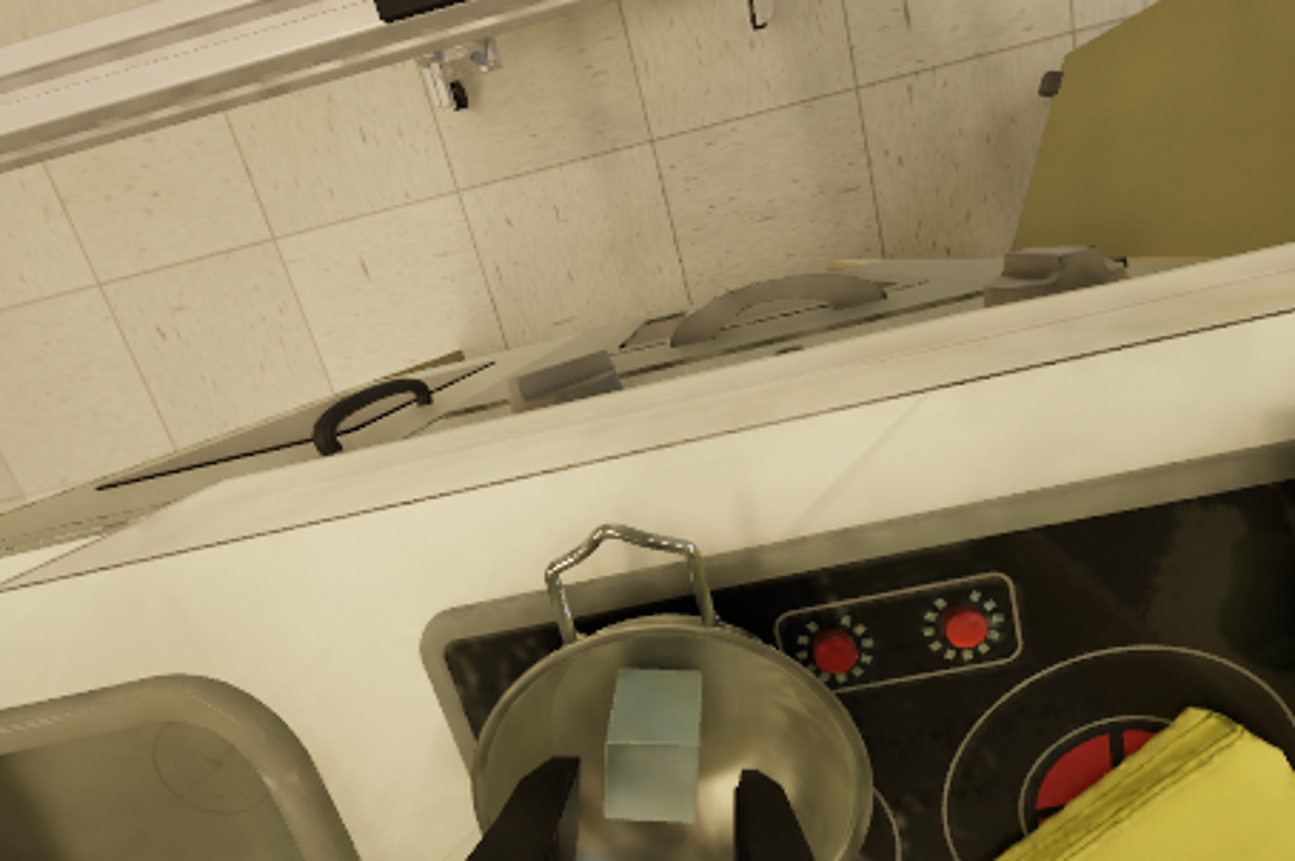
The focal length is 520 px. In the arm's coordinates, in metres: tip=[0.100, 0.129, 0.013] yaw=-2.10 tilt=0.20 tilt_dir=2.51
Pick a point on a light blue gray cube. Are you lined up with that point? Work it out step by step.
Light blue gray cube: pixel (657, 702)
Going straight down, the gripper lands at: (658, 779)
Gap right in the image: about -0.001 m
Gap up in the image: about 0.011 m
Image right, in the arm's axes = (cos(yaw), sin(yaw)) = (cos(-2.10), sin(-2.10)) = (-0.505, -0.863)
Image up, in the arm's axes = (-sin(yaw), cos(yaw)) = (0.863, -0.505)
Move = gap right * image right + gap up * image up = -0.001 * (-0.505, -0.863) + 0.011 * (0.863, -0.505) = (0.010, -0.005) m
Goal = tip + move = (0.100, 0.129) + (0.010, -0.005) = (0.110, 0.124) m
Length of the move = sqrt(0.010^2 + (-0.005)^2) = 0.011 m
Lined up (within 0.02 m)? 0.011 < 0.02, so yes
